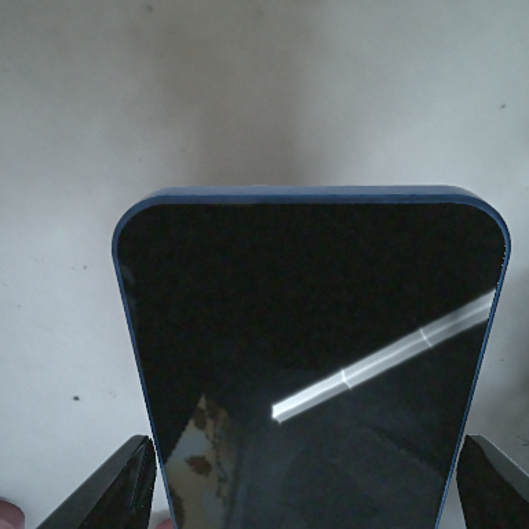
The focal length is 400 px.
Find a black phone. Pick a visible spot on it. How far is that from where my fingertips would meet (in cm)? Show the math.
Where the fingertips would meet: pixel (305, 454), depth ≈ 9.7 cm
Black phone: pixel (318, 380), depth ≈ 8.4 cm
Ahead = object depth - fingertip depth = 8.4 - 9.7 = -1.3 cm
Right of the fingertips ≈ 0.2 cm
Down from the fingertips ≈ -2.1 cm
Total distance = √(ahead² + right² + down²) = √((-1.3)² + 0.2² + (-2.1)²) = 2.5 cm
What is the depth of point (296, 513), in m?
0.10
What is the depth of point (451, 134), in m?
0.14
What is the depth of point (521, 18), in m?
0.12
